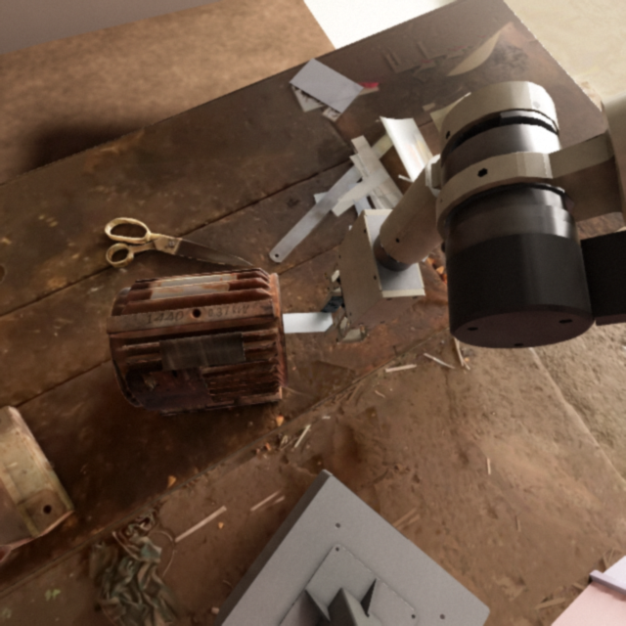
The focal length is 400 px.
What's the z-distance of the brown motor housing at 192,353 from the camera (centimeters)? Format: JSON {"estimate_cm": 39.5}
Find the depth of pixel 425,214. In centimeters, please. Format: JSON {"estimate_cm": 25.3}
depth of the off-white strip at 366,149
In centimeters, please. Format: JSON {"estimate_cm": 67.2}
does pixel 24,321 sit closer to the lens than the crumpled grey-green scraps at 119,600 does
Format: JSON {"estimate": true}
